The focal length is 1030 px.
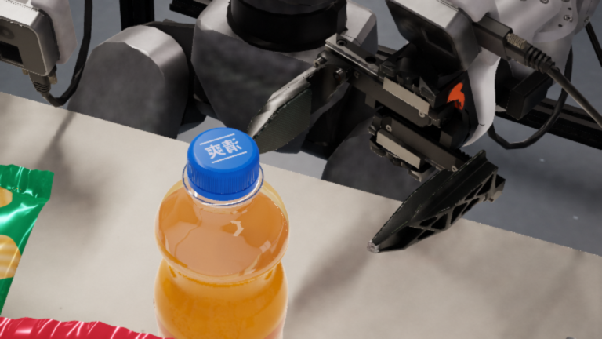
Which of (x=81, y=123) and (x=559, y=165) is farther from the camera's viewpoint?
(x=559, y=165)

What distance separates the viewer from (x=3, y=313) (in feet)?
1.737

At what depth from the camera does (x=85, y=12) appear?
0.649m

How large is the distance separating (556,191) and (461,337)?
1.229 m

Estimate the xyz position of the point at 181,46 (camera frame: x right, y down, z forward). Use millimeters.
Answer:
(-101, -104, 868)

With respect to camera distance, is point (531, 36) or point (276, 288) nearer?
point (276, 288)

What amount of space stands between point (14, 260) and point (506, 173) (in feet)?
4.479

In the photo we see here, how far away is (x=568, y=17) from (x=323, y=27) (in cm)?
25.5

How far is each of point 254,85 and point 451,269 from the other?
0.926ft

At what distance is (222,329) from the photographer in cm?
43.7

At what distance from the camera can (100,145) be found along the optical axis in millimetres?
622

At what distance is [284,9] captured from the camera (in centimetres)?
76.2

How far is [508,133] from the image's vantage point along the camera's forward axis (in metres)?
1.811

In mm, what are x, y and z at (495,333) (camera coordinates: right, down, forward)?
(103, 86, 541)

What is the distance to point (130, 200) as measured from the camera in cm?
59.1

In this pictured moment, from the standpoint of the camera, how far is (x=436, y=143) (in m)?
0.522

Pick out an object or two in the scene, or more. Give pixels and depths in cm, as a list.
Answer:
- orange soda bottle (225,273): 41.1 cm

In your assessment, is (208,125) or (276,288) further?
(208,125)
